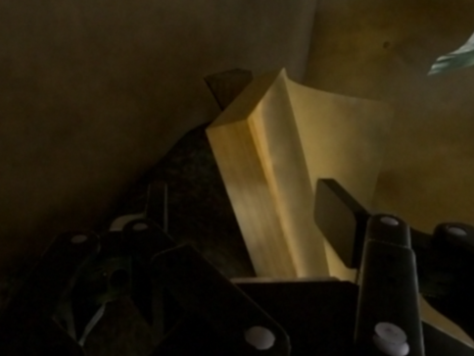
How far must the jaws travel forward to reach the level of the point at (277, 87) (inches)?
3.2 in
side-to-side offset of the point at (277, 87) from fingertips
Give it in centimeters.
3.6 cm to the right
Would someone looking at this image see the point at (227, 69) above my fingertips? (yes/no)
Yes
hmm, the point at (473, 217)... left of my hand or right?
Right
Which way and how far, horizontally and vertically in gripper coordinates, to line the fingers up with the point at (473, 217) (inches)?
11.3 in to the right and 4.8 in down
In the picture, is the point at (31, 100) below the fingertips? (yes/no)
No
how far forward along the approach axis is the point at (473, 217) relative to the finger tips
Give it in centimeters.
19.3 cm
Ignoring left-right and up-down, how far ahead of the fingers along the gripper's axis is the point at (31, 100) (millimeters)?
22 mm
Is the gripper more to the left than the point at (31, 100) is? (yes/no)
No
